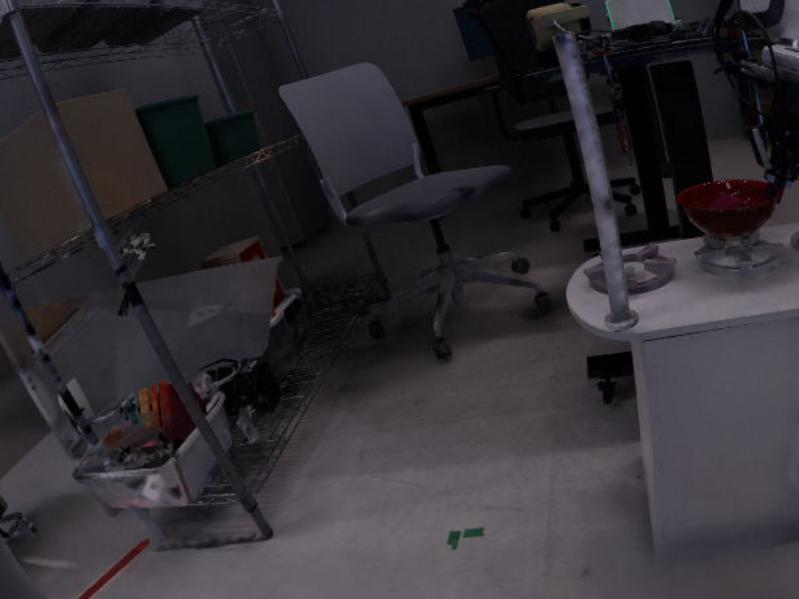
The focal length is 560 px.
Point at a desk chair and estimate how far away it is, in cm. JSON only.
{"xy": [355, 128], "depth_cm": 189.2}
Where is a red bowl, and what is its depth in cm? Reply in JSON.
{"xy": [763, 208], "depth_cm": 59.7}
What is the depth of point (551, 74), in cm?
87.9
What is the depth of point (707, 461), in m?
0.699
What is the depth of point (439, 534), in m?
1.071
